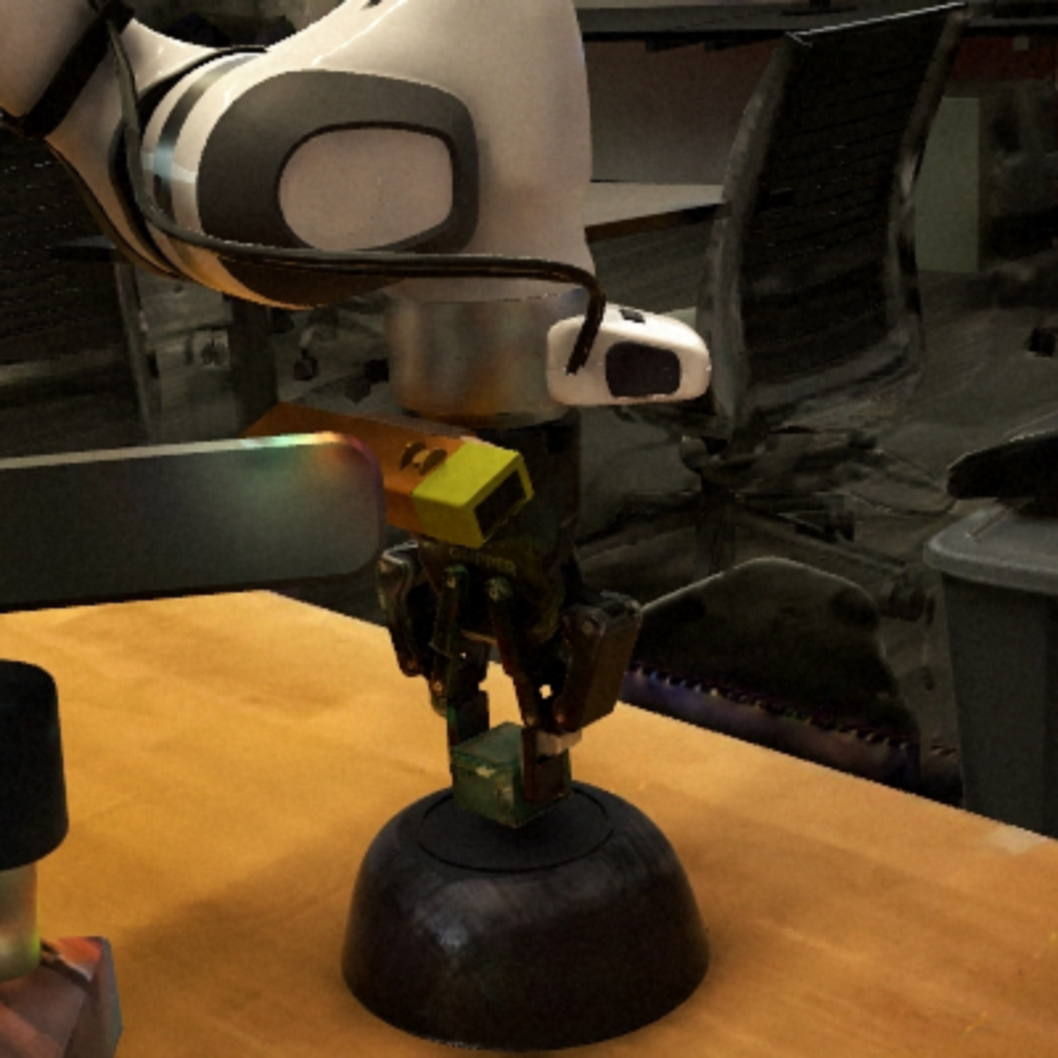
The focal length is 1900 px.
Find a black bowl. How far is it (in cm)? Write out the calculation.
Location: (493, 956)
Opposite edges: (344, 925), (700, 910)
Apparent span = √((700 - 344)² + (925 - 910)²) = 356 px
Physical span ≈ 15.9 cm
Distance = focal length · physical span / apparent span = 1900 · 15.9 / 356 = 84.9 cm
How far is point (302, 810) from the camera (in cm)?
103.8
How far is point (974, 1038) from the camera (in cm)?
78.7
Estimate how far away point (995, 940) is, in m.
0.855
